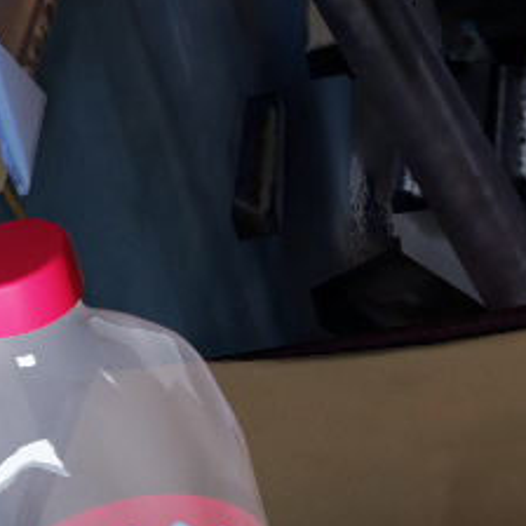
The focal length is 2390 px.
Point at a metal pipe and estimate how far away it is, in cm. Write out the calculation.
Position in the image: (419, 123)
Edge pixels: (403, 162), (476, 121)
Size in the image = √((476 − 403)² + (162 − 121)²) = 84 px
Actual size ≈ 4.0 cm
Depth = focal length × actual size ÷ size in the image = 2390 × 4.0 ÷ 84 = 113.8 cm
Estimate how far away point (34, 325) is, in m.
0.529
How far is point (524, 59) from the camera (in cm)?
143.6
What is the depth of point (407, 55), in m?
1.132
